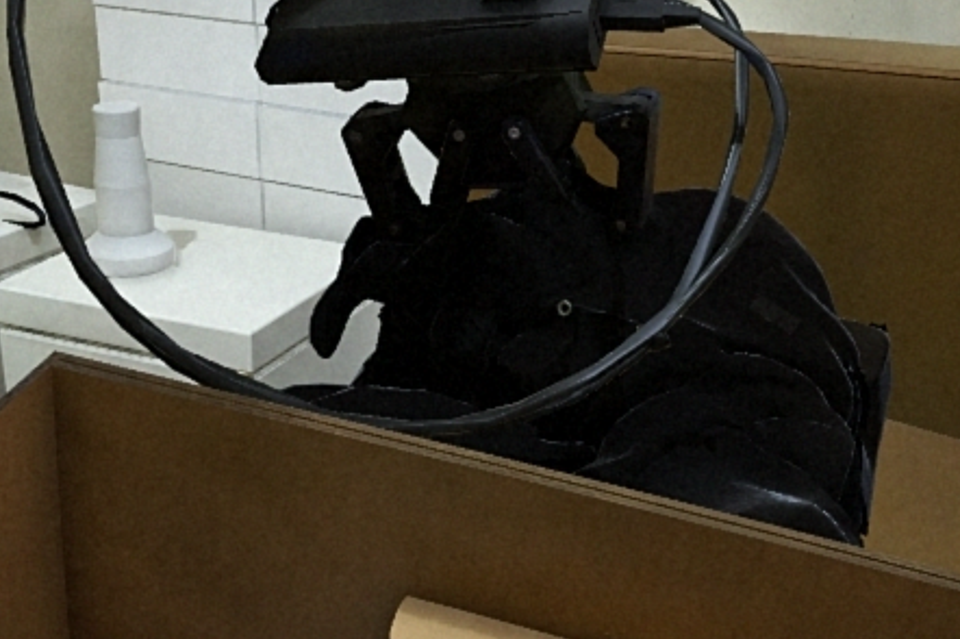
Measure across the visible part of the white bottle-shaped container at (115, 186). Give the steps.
True span ≈ 21.5 cm
Opposite edges: (95, 104), (138, 275)
Span in the image = √((138 − 95)² + (275 − 104)²) = 176 px
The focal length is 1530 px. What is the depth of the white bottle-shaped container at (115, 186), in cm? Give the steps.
Distance = focal length × true span / span in the image = 1530 × 21.5 / 176 = 186.9 cm
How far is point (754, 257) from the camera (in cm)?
68.3
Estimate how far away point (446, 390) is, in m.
0.741
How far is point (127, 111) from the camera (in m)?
1.870
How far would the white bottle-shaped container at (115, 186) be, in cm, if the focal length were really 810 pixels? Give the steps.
Distance = focal length × true span / span in the image = 810 × 21.5 / 176 = 98.9 cm
